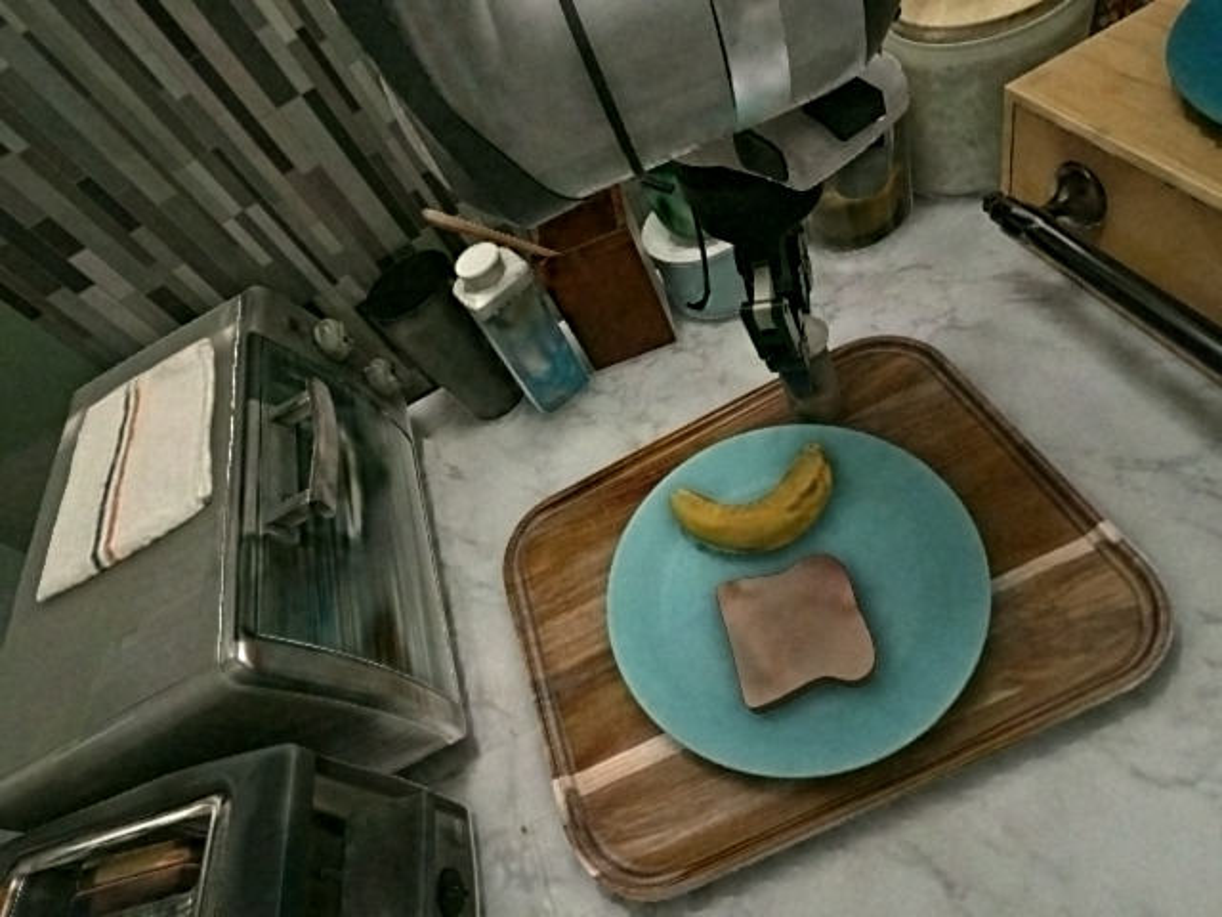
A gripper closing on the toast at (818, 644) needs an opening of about 9cm.
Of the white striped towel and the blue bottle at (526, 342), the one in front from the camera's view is the white striped towel.
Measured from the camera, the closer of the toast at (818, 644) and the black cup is the toast.
